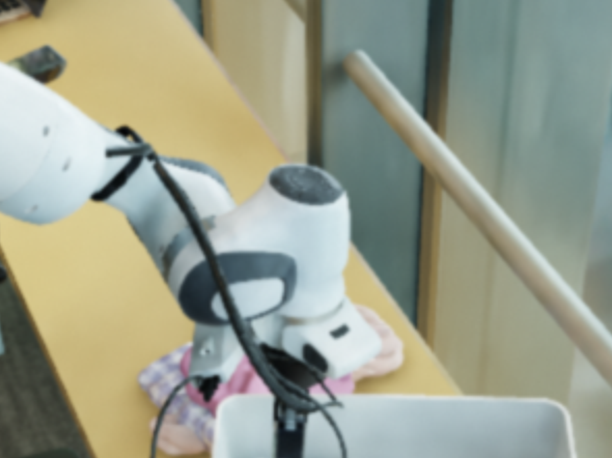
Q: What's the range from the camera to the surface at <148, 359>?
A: 2.08 meters
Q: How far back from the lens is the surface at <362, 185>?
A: 2.47 meters
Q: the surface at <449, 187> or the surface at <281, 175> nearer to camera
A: The surface at <281, 175>
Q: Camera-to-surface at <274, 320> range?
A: 1.54 meters
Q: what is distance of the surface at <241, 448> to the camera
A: 1.85 meters
